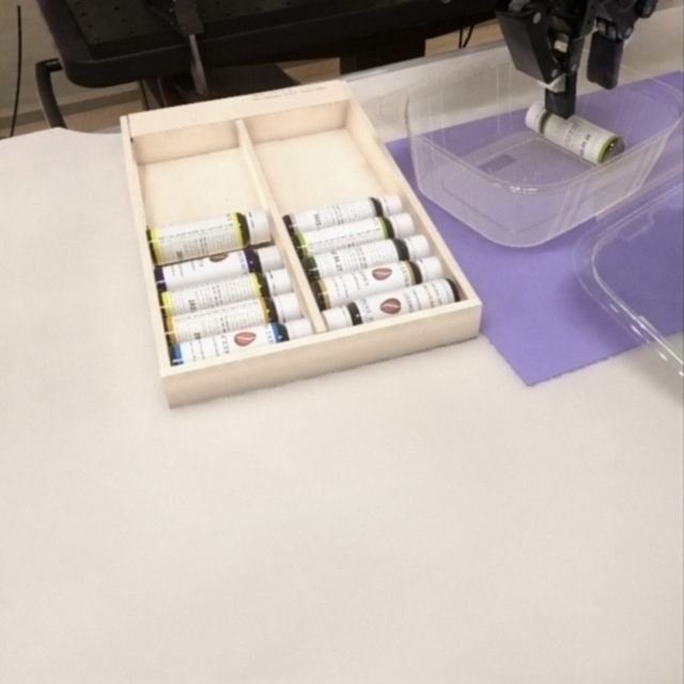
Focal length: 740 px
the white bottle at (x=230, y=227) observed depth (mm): 471
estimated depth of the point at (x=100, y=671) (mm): 301
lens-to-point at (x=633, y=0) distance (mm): 467
